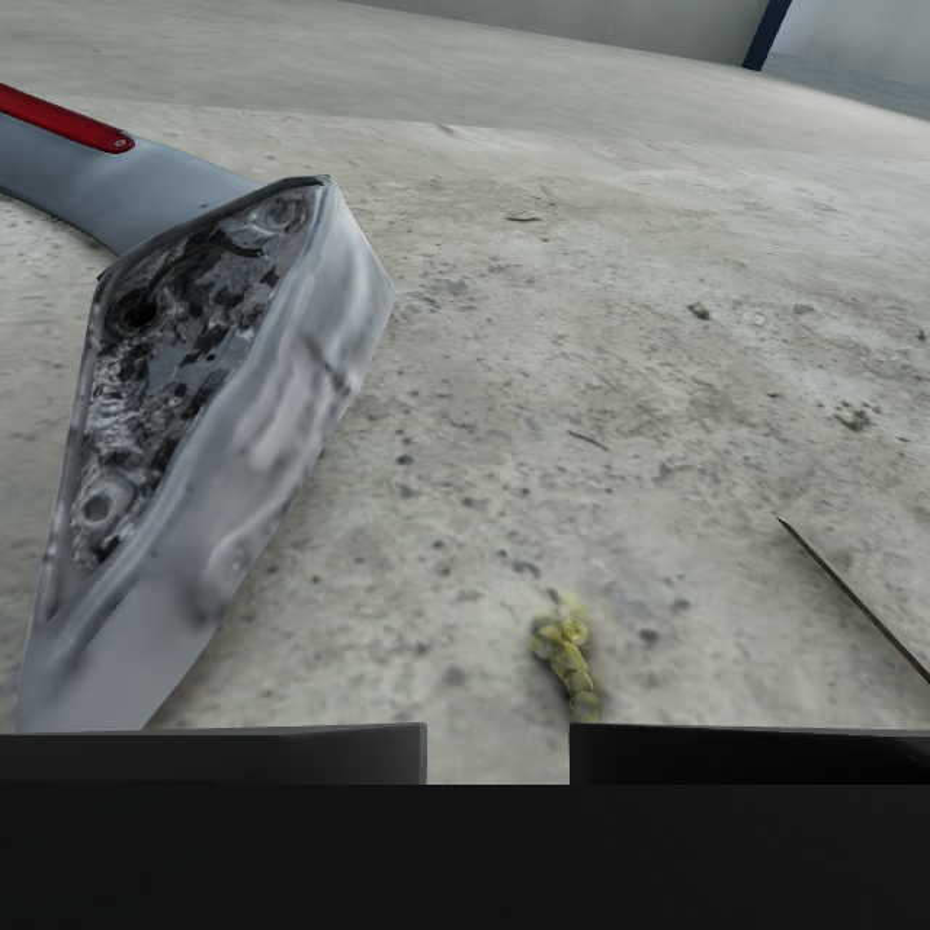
Q: Along the approach direction, how far is the spot at pixel (310,243) past the fingertips? Roughly is fine. Don't use digits.
A: five inches
Q: lateral delta fingertips to the spot at pixel (308,343)
Roughly is fine. Don't use digits.
A: left three inches
Q: What move in the plane normal to the approach direction makes the tool tip face the spot at pixel (310,243) head-on? Roughly is fine. Don't use digits.
A: left three inches; up seven inches
Q: Determine the displacement, expressed in the gripper frame, that brings the fingertips to the spot at pixel (241,250). Roughly is fine. Don't use digits.
A: left three inches; up five inches; forward three inches
Q: Forward distance along the gripper's axis, fingertips to the spot at pixel (308,343)? Roughly is fine. Don't use digits.
A: five inches
